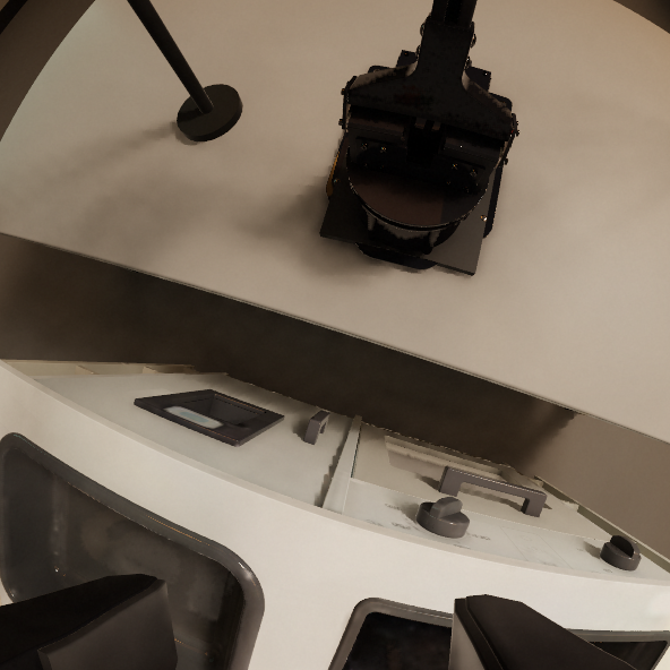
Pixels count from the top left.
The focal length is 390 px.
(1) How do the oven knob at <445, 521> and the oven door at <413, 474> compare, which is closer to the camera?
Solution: oven knob
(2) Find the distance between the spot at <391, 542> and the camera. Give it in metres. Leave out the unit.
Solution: 0.192
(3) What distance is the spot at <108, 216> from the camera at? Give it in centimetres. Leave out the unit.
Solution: 35.8
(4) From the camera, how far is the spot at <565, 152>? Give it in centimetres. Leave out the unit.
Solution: 32.0
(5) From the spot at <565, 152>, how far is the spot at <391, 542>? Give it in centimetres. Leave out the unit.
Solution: 38.7
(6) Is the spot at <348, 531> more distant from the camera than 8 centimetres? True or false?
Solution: true
